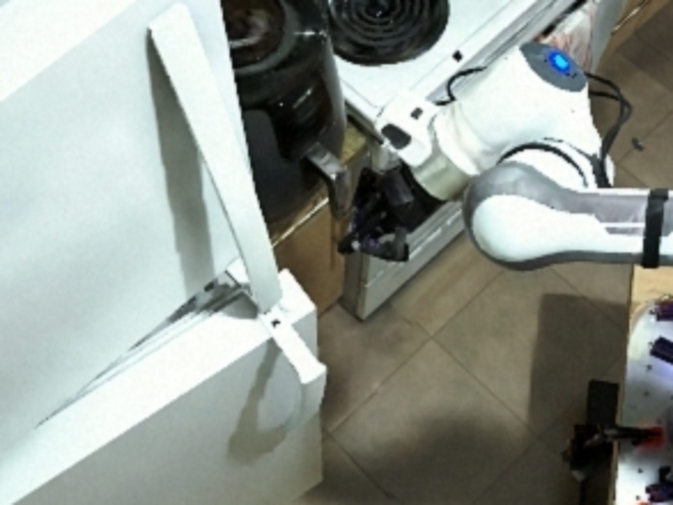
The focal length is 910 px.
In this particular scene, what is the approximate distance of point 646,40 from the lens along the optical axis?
2.659 metres

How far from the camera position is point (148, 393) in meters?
1.018

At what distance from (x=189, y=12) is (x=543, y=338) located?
177.0cm

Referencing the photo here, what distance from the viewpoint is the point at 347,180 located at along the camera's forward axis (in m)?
1.323

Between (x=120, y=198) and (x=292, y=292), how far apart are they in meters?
0.331

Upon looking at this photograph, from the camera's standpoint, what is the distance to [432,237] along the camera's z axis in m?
2.233

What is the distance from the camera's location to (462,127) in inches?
36.09

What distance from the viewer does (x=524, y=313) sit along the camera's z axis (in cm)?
231.6

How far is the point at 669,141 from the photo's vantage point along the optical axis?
2.525 metres

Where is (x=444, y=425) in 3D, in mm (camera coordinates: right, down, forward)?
(258, 420, 2193)

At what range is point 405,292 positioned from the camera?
7.654 feet

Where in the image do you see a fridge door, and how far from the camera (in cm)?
(97, 111), 67.5 cm

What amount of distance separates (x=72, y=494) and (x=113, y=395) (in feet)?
0.499

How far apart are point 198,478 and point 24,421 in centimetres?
46.9

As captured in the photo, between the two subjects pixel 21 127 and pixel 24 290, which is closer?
pixel 21 127

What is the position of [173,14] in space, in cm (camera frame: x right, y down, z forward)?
(-11.8, -16.9, 65.4)
